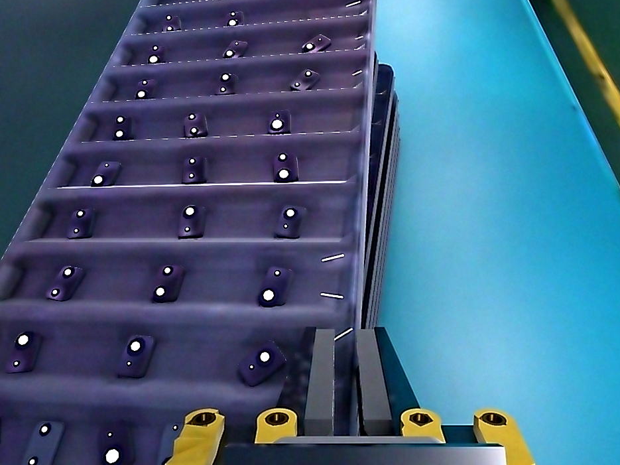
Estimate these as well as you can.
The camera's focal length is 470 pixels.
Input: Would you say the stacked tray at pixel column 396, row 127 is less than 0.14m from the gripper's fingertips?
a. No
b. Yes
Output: a.
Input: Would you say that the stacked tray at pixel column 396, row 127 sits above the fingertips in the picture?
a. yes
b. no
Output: a.
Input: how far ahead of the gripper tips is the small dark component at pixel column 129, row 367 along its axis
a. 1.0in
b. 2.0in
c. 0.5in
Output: c.
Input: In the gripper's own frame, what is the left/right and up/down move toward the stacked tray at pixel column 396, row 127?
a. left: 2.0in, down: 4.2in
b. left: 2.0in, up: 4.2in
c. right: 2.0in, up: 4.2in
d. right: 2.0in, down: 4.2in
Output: c.
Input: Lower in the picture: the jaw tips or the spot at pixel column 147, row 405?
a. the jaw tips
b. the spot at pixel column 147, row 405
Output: b.
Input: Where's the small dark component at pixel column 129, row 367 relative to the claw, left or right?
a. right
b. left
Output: b.
